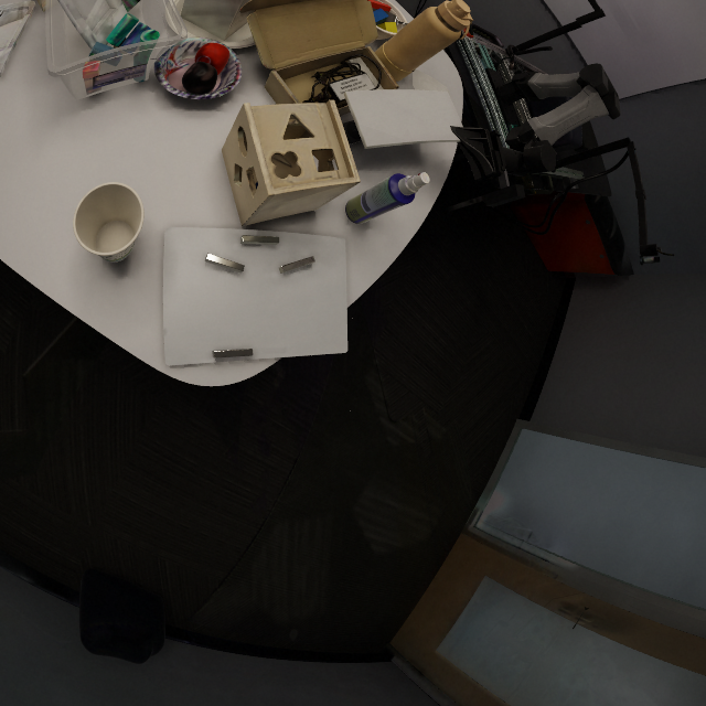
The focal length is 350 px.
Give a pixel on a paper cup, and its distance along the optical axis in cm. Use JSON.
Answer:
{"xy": [117, 231], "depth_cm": 39.8}

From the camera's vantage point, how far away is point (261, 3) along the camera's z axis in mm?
356

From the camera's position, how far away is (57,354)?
0.915 meters

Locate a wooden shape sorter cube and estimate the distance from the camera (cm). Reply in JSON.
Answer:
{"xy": [306, 188], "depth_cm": 40.8}

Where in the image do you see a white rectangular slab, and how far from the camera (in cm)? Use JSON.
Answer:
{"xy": [407, 121], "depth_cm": 52.1}

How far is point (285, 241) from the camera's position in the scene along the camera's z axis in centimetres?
53.8

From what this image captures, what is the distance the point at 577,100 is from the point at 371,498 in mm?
1736

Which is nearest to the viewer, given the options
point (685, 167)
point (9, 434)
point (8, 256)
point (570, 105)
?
point (8, 256)

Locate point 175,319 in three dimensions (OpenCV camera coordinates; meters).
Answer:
(-0.254, -0.048, 0.459)

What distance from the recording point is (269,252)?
52.6 cm

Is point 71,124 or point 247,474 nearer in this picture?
point 71,124

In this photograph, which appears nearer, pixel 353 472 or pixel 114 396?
pixel 114 396

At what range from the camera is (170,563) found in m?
1.137

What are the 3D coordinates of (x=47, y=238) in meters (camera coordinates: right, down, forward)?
(-0.435, -0.163, 0.349)

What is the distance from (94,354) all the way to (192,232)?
2.838 feet

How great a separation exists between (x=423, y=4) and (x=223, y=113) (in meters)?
1.778

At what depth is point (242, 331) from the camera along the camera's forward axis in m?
0.513

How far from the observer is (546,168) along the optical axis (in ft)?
1.827

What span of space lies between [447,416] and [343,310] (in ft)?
4.746

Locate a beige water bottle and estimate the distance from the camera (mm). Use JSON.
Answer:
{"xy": [415, 34], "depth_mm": 485}

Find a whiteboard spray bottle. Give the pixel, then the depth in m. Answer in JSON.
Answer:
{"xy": [380, 193], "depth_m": 0.504}

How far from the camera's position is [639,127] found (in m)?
1.188
